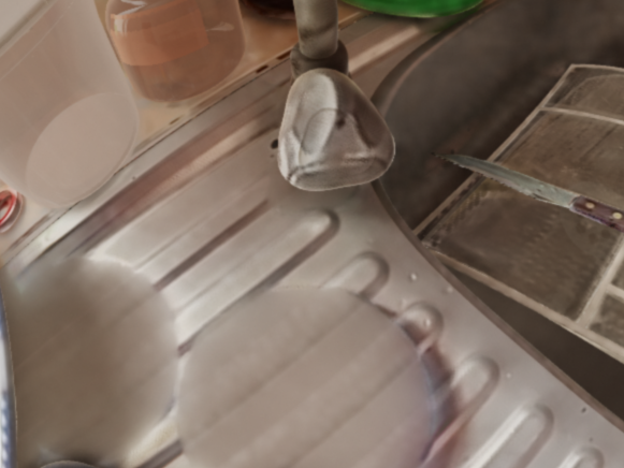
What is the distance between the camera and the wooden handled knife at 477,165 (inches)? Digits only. 12.0
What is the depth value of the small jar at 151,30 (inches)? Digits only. 7.0
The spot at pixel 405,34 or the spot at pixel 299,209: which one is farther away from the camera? spot at pixel 405,34
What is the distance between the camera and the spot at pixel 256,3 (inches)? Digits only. 9.9
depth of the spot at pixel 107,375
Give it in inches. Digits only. 6.7
